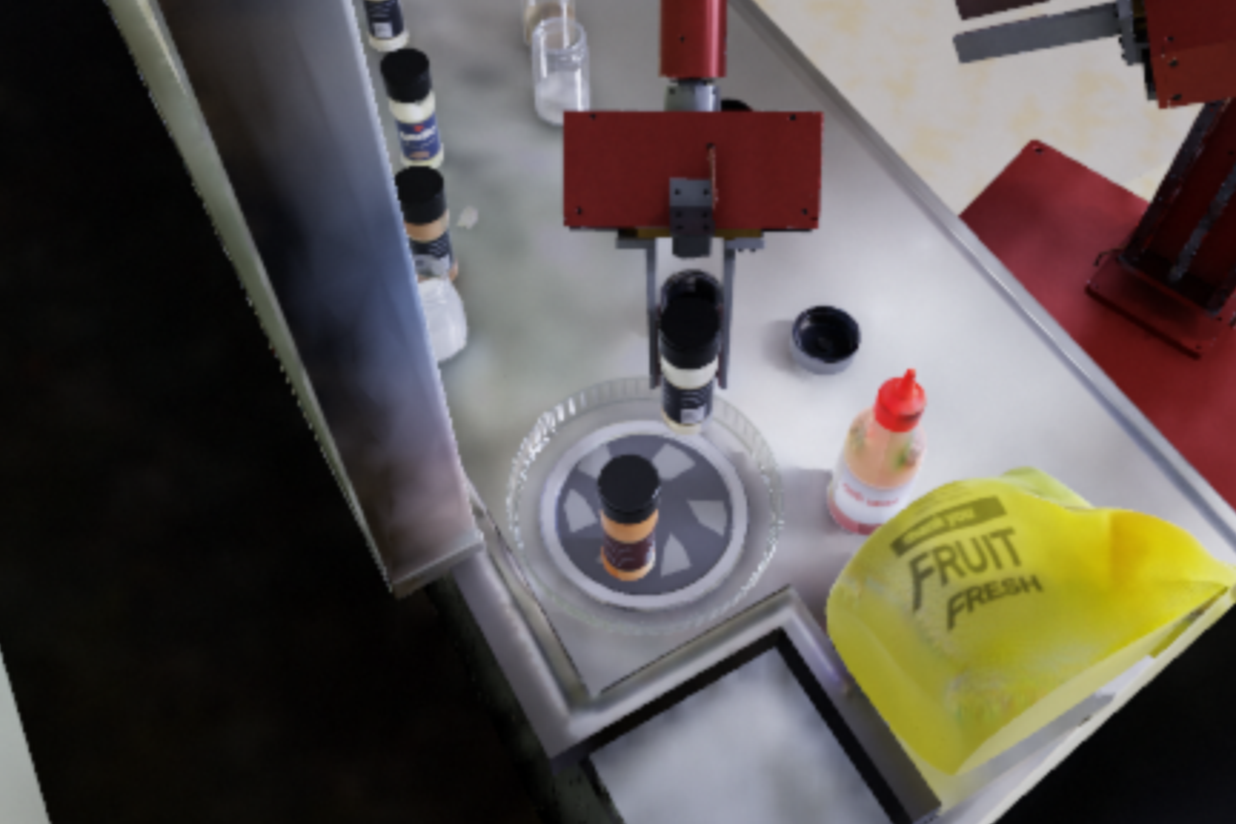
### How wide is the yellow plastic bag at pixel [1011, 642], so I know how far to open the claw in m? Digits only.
0.196

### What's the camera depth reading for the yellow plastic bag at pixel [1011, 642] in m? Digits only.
0.644

